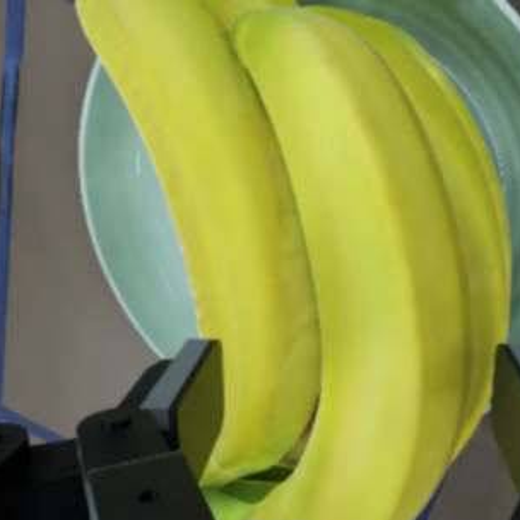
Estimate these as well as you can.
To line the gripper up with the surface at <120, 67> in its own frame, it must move 7.0 cm up.
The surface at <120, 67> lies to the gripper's left.
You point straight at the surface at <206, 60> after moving 4.1 cm left and 7.2 cm up.
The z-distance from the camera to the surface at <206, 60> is 18.1 cm.
